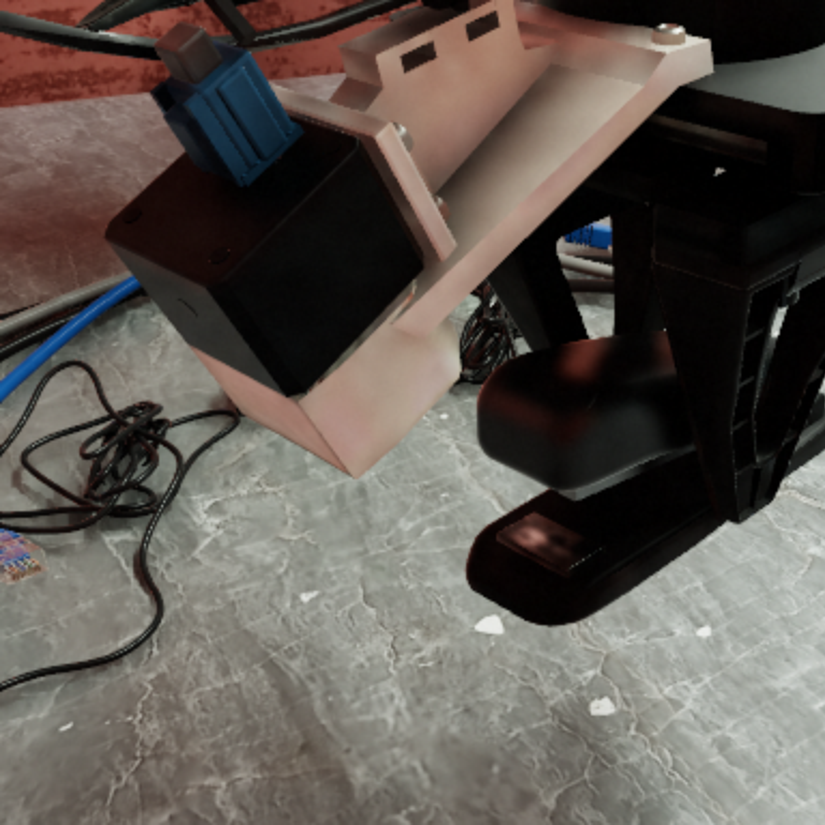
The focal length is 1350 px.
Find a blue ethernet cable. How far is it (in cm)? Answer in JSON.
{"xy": [71, 331], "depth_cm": 56.8}
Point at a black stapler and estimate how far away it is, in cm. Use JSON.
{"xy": [641, 482], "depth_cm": 29.7}
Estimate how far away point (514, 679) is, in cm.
38.2
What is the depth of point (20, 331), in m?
0.58
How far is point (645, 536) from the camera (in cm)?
27.8
